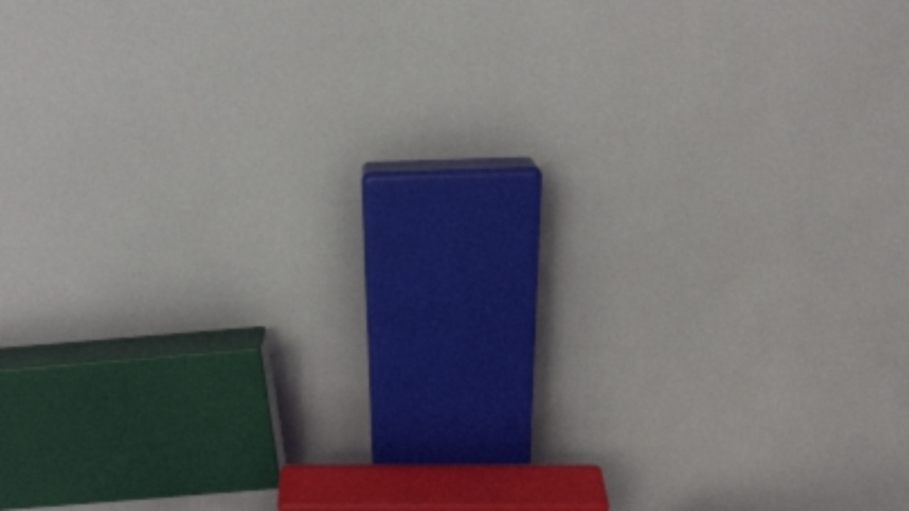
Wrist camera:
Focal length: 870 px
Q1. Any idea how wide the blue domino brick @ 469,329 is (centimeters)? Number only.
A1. 2.1

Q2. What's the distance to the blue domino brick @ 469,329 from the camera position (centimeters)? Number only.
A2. 10.9

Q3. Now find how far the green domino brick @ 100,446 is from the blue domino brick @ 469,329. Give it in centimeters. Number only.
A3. 5.1

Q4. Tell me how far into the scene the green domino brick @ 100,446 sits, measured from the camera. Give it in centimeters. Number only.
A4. 11.4

